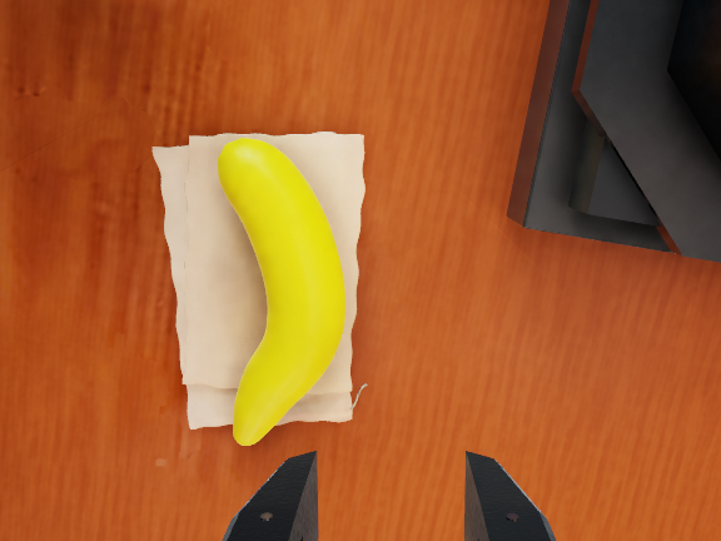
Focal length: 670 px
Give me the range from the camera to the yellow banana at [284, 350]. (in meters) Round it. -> 0.25 metres
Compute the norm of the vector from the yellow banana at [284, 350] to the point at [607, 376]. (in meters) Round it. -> 0.14 metres
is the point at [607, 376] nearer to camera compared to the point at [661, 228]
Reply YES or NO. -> NO
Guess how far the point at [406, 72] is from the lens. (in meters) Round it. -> 0.26 metres
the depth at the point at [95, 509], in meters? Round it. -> 0.30 metres
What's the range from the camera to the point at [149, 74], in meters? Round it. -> 0.26 metres
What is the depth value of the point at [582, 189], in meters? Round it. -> 0.22 metres
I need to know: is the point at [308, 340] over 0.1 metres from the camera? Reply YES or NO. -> YES
